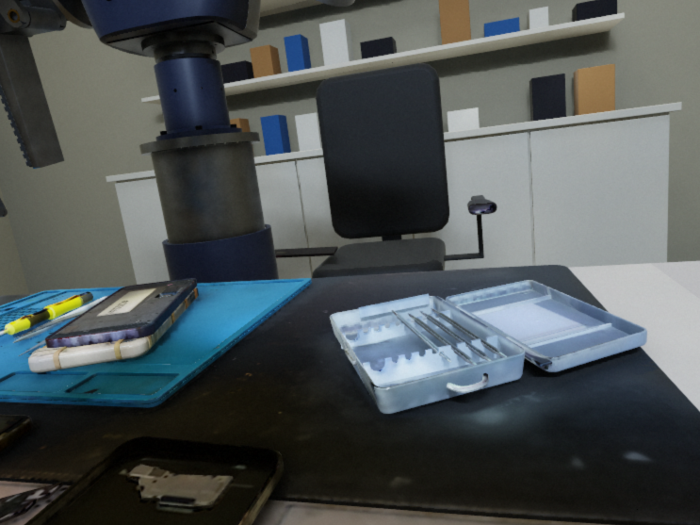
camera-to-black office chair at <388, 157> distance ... 163.4 cm
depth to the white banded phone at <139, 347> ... 31.5 cm
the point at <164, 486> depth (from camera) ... 18.1 cm
